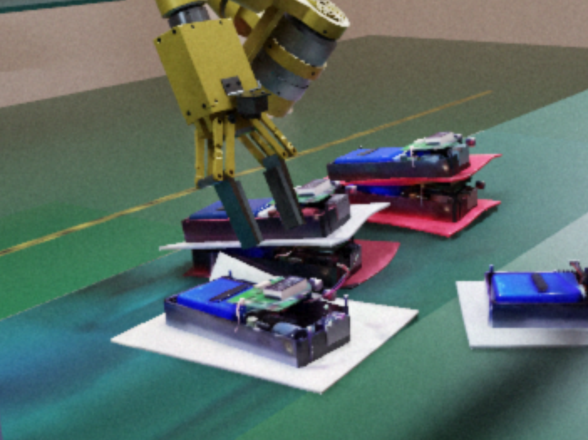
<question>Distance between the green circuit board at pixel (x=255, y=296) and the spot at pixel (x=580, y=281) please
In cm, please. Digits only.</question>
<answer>35.7</answer>
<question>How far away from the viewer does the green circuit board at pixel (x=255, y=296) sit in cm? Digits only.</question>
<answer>106.6</answer>
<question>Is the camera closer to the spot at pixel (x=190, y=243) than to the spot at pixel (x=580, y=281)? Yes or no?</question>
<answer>no</answer>
